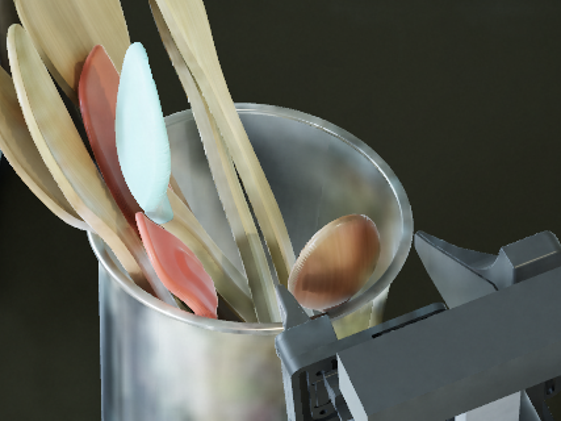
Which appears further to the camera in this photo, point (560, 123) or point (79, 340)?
point (560, 123)

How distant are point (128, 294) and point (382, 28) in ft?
1.384

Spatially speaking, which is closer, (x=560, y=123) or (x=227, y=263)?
(x=227, y=263)

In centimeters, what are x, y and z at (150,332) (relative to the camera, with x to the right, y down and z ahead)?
(-5.6, 5.3, 95.6)

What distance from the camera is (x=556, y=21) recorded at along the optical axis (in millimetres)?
1345

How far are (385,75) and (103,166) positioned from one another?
1.294ft

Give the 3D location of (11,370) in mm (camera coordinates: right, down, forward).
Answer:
(-136, 80, 1113)

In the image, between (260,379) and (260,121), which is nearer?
(260,379)

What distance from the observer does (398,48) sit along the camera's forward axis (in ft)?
4.319

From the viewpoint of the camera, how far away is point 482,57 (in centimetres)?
131.6

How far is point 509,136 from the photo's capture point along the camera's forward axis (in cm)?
126.7

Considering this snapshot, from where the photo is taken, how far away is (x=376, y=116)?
1271mm

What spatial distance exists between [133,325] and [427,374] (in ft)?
0.905

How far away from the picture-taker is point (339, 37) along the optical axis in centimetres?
132.0

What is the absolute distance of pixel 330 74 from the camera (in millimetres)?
1295

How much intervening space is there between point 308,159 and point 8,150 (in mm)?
210

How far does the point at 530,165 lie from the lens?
4.101 feet
